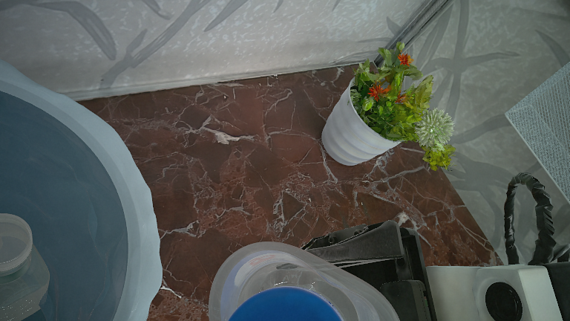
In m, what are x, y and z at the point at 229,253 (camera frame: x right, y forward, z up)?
(-0.073, 0.580, -0.122)

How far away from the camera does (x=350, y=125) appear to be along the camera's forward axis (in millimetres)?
674

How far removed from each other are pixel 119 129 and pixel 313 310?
0.555 m

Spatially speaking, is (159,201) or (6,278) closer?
(6,278)

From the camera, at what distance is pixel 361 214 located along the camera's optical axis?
0.721 metres

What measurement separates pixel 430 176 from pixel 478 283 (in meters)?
0.664

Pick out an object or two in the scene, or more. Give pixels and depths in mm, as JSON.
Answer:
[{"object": "white wire mesh basket", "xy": [525, 140], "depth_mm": 686}, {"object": "white flower pot", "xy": [355, 136], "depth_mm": 679}]

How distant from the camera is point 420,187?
0.824 meters

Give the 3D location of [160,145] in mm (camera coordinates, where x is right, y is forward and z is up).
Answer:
(-174, 612, 21)

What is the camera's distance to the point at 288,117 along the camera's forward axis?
2.477 ft

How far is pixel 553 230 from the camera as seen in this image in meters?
0.263

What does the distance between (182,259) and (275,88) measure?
358 millimetres

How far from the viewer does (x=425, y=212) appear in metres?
0.795

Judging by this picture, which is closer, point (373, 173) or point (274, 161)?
point (274, 161)

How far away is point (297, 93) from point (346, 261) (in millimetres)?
584

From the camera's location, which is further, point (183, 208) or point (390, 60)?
point (390, 60)

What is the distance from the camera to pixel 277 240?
2.043 ft

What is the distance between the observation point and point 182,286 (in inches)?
20.84
